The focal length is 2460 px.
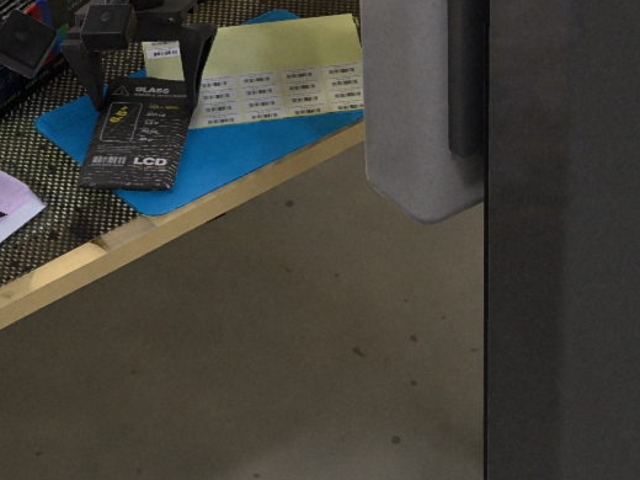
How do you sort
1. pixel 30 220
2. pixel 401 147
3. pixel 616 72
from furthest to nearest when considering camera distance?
pixel 30 220
pixel 401 147
pixel 616 72

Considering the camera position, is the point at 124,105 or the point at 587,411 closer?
the point at 587,411

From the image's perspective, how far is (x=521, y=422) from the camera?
204.4 cm

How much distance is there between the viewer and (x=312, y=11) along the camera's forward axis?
8.102 ft

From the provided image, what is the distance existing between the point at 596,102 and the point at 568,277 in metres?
0.157

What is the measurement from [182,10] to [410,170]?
0.395 meters

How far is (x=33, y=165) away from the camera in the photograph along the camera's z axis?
2283mm

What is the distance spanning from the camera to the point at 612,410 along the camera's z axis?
6.635 ft

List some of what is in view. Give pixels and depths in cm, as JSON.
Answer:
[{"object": "black perforated mat", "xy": [51, 171], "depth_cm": 227.4}, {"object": "blue mat", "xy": [257, 147], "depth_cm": 228.8}, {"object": "black screen packet", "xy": [153, 138], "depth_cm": 228.8}]

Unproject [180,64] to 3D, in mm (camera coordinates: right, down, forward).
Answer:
(-136, -171, 2398)

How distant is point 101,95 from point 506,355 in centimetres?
53.4

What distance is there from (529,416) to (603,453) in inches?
2.88

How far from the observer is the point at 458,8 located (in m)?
1.853

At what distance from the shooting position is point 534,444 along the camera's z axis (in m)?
2.040

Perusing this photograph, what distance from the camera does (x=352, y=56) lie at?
7.869ft

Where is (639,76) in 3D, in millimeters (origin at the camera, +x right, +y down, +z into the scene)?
(237, -121, 1825)

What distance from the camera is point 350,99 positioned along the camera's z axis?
92.19 inches

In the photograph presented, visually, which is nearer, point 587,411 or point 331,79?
point 587,411
